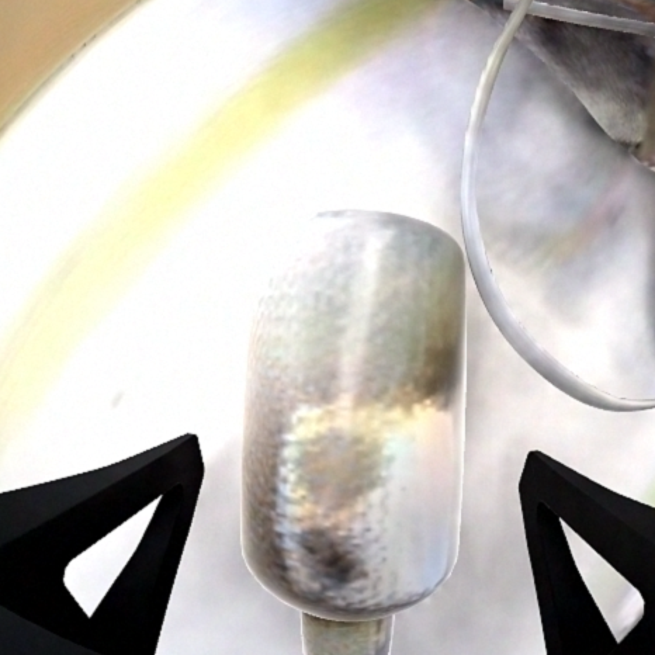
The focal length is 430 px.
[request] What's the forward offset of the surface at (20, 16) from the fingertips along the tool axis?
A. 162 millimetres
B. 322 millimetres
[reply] A
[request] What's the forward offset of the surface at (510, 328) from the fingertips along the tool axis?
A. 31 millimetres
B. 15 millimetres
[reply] B
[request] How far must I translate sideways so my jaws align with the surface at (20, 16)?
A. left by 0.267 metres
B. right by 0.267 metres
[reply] A
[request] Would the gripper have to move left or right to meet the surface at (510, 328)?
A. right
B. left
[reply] A
